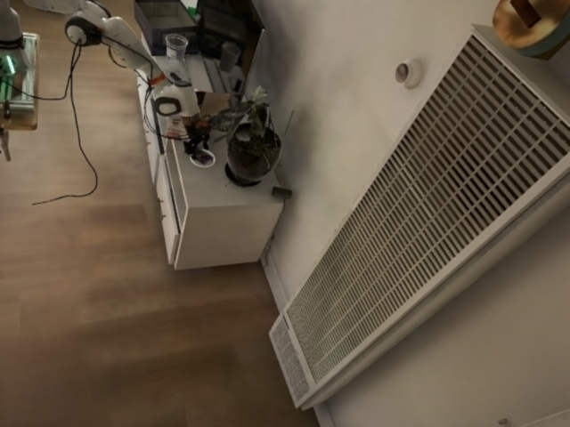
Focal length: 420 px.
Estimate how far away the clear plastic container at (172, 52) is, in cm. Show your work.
Actual size: about 16.8 cm
Edges: (176, 34), (176, 66)
Size in the image = 66 - 34 = 32 px
Depth = focal length * actual size / size in the image = 420 * 16.8 / 32 = 220.5 cm
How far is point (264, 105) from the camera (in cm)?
171.5
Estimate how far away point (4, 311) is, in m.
1.865
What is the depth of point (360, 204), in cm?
132.9
